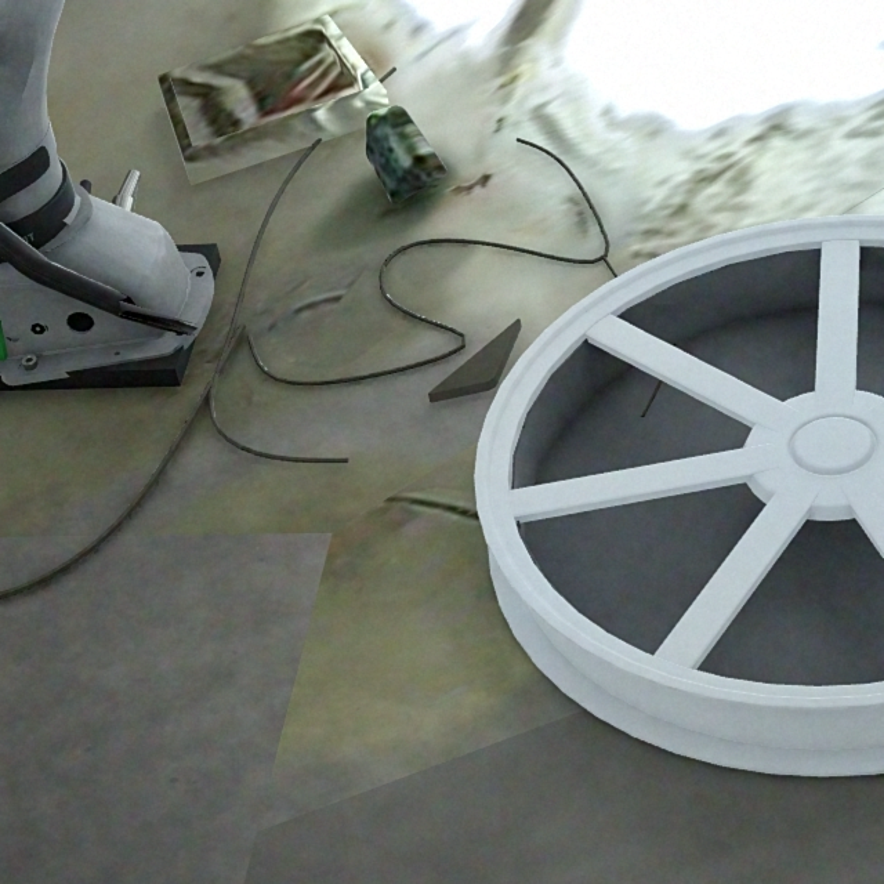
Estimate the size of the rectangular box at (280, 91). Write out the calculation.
Physical span ≈ 19.2 cm
Endpoints: (172, 128), (365, 64)
Span in pixels = √((365 − 172)² + (128 − 64)²) = 203 px
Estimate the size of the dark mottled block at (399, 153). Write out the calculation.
Physical span ≈ 8.6 cm
Endpoints: (375, 110), (421, 190)
Span in pixels = √((421 − 375)² + (190 − 110)²) = 92 px
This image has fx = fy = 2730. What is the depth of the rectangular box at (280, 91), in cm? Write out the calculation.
Depth = focal length × physical span ÷ span in pixels = 2730 × 19.2 ÷ 203 = 258.2 cm
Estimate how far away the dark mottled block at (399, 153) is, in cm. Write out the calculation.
Depth = focal length × physical span ÷ span in pixels = 2730 × 8.6 ÷ 92 = 255.2 cm
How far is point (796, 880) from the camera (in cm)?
182.8
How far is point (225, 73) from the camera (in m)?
2.638
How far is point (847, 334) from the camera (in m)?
2.132
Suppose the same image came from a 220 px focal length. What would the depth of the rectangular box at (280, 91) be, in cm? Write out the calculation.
Depth = focal length × physical span ÷ span in pixels = 220 × 19.2 ÷ 203 = 20.8 cm
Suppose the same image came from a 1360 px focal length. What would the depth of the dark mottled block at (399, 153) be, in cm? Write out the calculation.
Depth = focal length × physical span ÷ span in pixels = 1360 × 8.6 ÷ 92 = 127.1 cm
